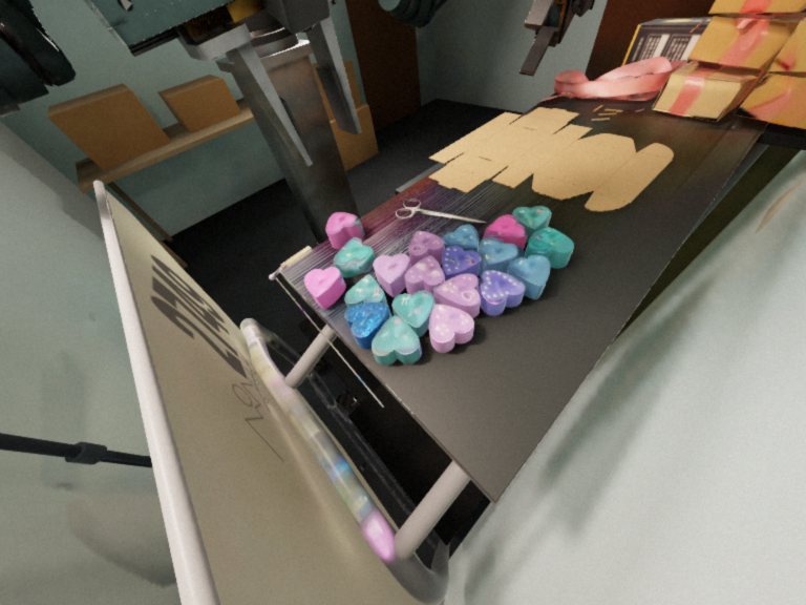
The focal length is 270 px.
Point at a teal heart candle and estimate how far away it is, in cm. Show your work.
Location: (360, 262)
Opposite edges: (344, 244), (364, 272)
Apparent size = √((364 − 344)² + (272 − 244)²) = 34 px
True size ≈ 4.1 cm
Distance = focal length × true size / apparent size = 270 × 4.1 / 34 = 32.6 cm
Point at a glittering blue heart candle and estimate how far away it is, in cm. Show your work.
Location: (359, 325)
Opposite edges: (351, 331), (391, 313)
Apparent size = √((391 − 351)² + (331 − 313)²) = 44 px
True size ≈ 4.2 cm
Distance = focal length × true size / apparent size = 270 × 4.2 / 44 = 25.8 cm
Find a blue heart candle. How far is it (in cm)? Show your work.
Location: (493, 252)
Opposite edges: (479, 256), (523, 254)
Apparent size = √((523 − 479)² + (256 − 254)²) = 44 px
True size ≈ 4.3 cm
Distance = focal length × true size / apparent size = 270 × 4.3 / 44 = 26.4 cm
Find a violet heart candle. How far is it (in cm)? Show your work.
Location: (510, 288)
Opposite edges: (478, 288), (521, 300)
Apparent size = √((521 − 478)² + (300 − 288)²) = 45 px
True size ≈ 4.2 cm
Distance = focal length × true size / apparent size = 270 × 4.2 / 45 = 25.2 cm
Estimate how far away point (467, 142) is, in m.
0.470
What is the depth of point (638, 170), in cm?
35.2
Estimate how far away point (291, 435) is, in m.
0.302
